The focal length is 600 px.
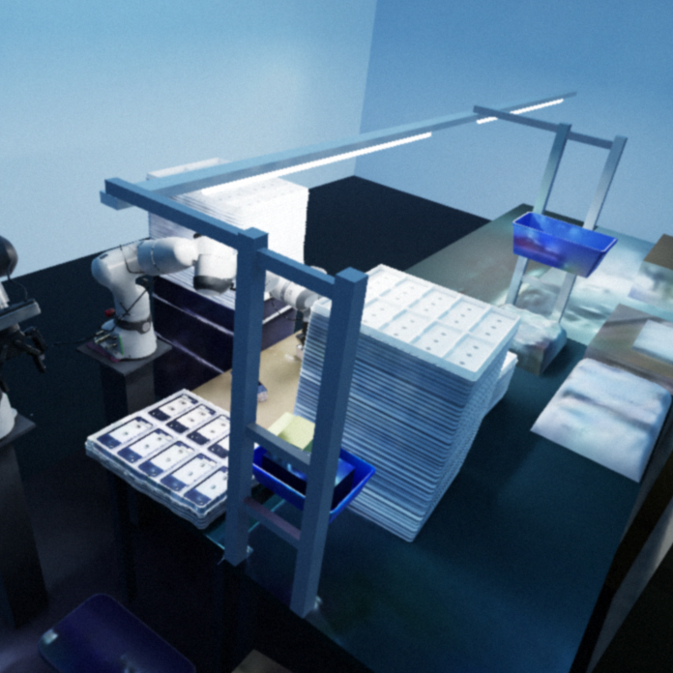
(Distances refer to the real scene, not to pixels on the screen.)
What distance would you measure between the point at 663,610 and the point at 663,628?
69 mm

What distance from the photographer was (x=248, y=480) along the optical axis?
55.75 inches

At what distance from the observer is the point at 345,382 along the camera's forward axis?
1.098m

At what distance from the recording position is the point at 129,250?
1.913 m

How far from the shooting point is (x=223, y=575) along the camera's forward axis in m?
1.698

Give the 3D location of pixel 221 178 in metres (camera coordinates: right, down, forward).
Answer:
(-0.288, -0.397, 1.504)

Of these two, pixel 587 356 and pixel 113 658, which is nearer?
pixel 113 658

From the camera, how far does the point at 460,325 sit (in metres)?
1.609

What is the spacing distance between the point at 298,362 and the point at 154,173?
0.892 metres

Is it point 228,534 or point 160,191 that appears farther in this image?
point 228,534

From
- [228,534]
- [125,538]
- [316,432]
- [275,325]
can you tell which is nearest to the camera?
[316,432]

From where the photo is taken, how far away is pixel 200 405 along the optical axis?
6.653 feet

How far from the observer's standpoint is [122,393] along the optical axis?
2154mm

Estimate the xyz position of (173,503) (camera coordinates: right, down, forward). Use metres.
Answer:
(-0.456, 0.468, 1.663)

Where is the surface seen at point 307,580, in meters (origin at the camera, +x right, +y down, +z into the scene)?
(-0.068, 0.567, 1.374)

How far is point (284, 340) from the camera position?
2509 millimetres

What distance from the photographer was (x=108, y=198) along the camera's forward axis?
1.290 meters

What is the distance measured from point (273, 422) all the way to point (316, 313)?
24.40 inches

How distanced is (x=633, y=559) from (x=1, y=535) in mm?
2359

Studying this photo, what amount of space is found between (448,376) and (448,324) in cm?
21.0

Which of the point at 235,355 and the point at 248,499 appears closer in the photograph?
the point at 235,355

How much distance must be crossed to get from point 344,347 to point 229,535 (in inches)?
28.94

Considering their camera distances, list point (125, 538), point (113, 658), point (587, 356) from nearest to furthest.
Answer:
point (113, 658) → point (125, 538) → point (587, 356)
